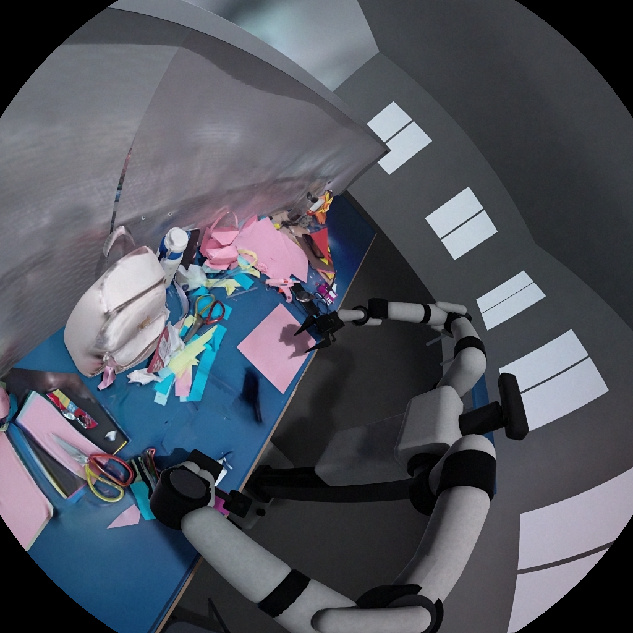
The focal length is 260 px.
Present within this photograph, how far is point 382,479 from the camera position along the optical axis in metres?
0.512

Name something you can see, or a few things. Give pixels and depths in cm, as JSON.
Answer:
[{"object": "pink folded paper crafts", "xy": [224, 237], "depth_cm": 78.0}, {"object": "cream backpack", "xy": [96, 324], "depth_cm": 32.5}, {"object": "teal paper strip", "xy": [142, 491], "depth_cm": 37.6}, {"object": "pink paper sheet", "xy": [280, 365], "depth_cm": 84.3}]

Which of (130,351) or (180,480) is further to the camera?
(130,351)

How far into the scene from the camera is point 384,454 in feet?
1.653

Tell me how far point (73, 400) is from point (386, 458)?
2.329 ft

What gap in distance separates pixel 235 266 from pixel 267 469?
2.962 ft

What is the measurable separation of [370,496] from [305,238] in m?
1.222

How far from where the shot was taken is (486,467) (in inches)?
10.15

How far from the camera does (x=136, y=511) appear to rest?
0.343 metres

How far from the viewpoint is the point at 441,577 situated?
0.482ft

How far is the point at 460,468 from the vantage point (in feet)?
0.893

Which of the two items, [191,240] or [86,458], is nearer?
[86,458]

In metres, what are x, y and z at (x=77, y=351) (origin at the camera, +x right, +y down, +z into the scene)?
(-0.473, 0.069, 0.351)

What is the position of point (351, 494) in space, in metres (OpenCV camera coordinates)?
(0.108, 0.552, 0.661)

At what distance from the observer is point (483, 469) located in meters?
0.255

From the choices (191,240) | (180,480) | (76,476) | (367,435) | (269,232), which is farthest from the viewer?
(269,232)

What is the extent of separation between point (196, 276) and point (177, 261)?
0.197 meters

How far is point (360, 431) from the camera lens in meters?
0.658
